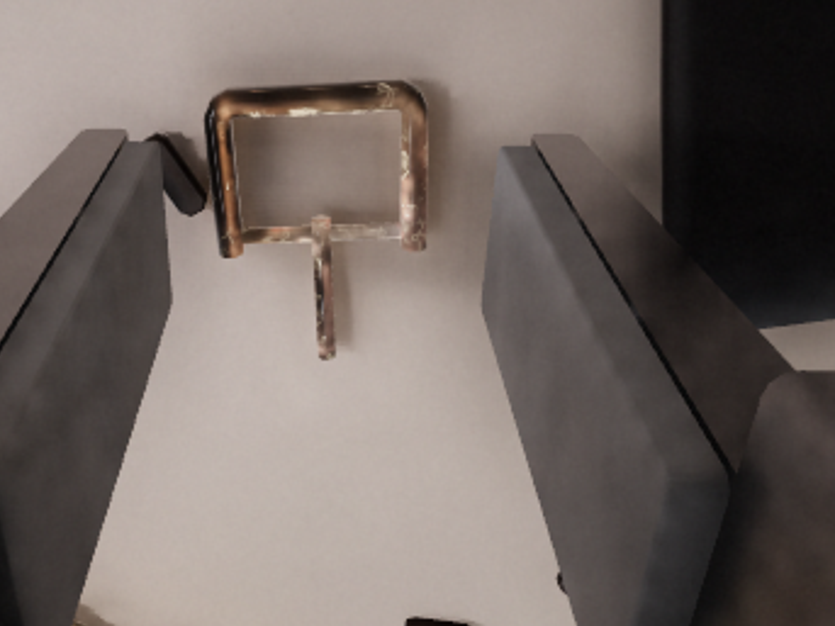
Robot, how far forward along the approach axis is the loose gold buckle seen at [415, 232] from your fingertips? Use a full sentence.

The forward offset of the loose gold buckle seen at [415, 232] from the gripper's fingertips along the gripper's axis is 11mm.

